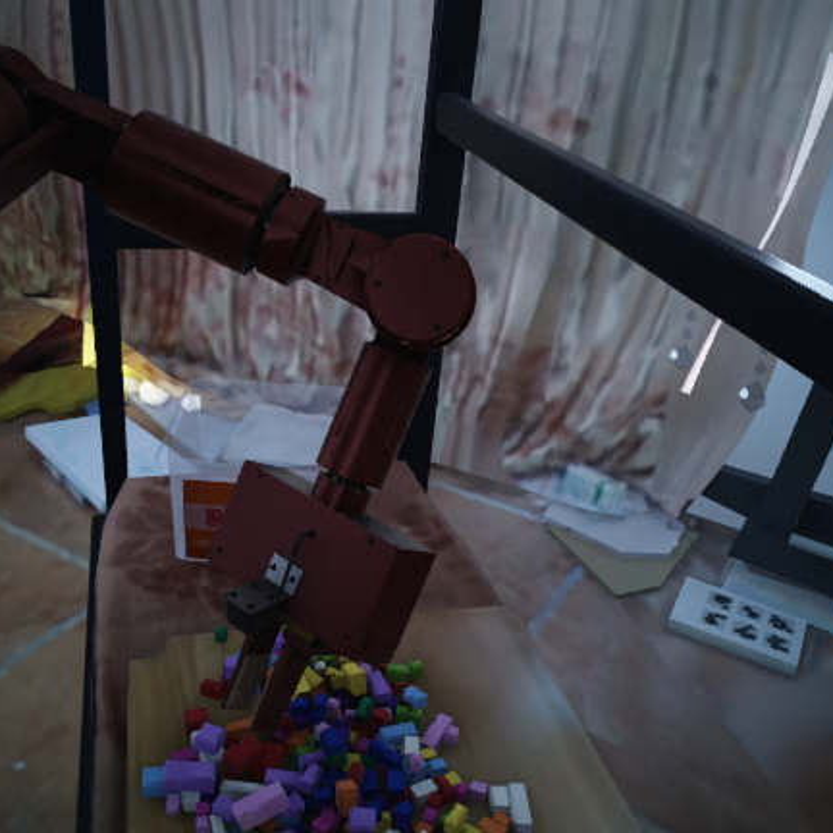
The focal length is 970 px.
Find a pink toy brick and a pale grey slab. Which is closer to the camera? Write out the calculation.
Pink toy brick: at (255, 810), depth ≈ 58.7 cm
Pale grey slab: at (643, 540), depth ≈ 177.0 cm
Depths: 58.7 < 177.0
Answer: pink toy brick
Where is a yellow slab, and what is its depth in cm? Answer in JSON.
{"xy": [45, 394], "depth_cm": 220.6}
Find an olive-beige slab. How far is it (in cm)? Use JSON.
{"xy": [598, 562], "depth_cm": 172.4}
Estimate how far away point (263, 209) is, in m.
0.56
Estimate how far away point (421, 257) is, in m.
0.52
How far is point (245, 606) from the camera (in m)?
0.58
